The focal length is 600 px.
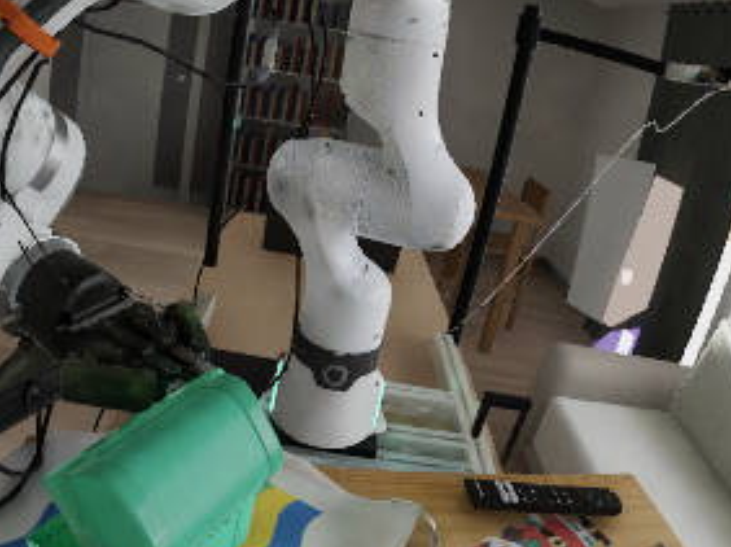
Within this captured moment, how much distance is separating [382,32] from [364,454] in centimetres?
53.9

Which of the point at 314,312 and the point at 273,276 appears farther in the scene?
the point at 273,276

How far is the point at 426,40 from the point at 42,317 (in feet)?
1.516

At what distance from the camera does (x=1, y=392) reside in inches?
15.11

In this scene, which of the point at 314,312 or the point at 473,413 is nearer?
the point at 314,312

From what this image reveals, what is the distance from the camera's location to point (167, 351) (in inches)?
14.83

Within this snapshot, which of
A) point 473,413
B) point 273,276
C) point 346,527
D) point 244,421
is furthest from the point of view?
point 273,276

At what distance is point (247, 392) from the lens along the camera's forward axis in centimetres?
33.3

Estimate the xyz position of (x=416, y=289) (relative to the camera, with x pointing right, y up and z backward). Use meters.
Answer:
(0.131, -0.040, -1.559)

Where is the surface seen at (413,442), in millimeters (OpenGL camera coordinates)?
(73, -245, -862)

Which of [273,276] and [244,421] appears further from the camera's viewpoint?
[273,276]

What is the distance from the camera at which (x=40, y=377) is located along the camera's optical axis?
1.368ft

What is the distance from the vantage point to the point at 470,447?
34.46 inches

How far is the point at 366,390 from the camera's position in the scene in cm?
79.5

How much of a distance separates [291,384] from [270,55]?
0.440m

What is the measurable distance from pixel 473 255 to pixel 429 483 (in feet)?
2.375

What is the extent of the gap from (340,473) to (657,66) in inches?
35.90

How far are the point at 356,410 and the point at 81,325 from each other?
485 mm

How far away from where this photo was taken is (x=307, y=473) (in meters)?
0.481

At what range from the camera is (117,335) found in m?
0.364

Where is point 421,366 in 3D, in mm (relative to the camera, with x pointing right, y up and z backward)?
(111, -181, -1173)

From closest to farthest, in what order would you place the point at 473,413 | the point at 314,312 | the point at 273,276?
the point at 314,312 → the point at 473,413 → the point at 273,276

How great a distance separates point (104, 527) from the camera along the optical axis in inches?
9.62
